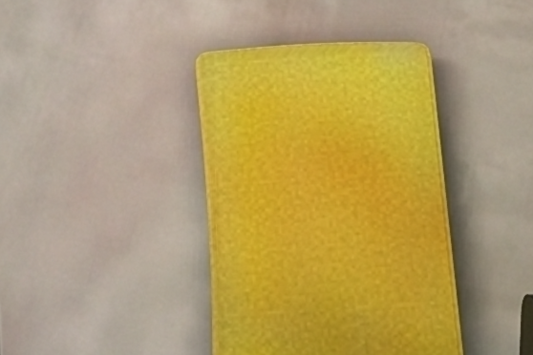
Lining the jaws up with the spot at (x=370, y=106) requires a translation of 3 cm to the right and 2 cm up.
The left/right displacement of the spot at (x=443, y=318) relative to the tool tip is 5 cm to the right.
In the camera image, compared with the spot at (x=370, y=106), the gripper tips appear lower.
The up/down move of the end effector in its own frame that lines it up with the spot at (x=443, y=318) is 4 cm down.
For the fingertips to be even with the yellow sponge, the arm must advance 10 cm.
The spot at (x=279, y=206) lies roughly 10 cm from the fingertips.
